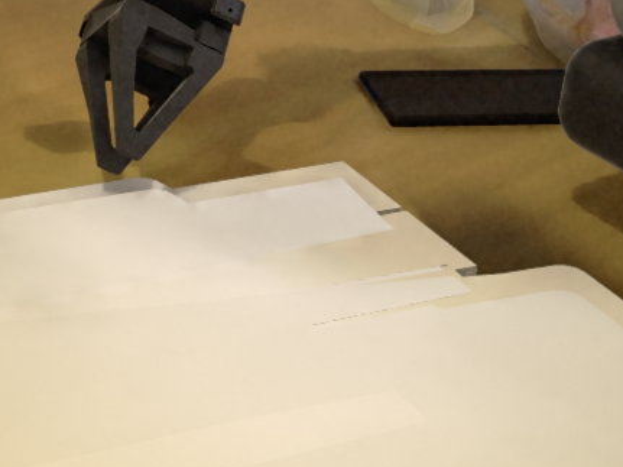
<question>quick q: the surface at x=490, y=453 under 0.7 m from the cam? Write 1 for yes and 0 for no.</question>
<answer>0</answer>
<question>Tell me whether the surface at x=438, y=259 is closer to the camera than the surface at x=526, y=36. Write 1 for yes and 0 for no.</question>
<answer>1</answer>
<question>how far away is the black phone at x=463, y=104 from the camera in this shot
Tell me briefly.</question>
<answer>1.45 m or so.</answer>
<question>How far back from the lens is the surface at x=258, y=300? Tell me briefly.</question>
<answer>1.17 m from the camera.</answer>
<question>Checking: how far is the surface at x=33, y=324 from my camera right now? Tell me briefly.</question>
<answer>Maybe 1.12 m.</answer>
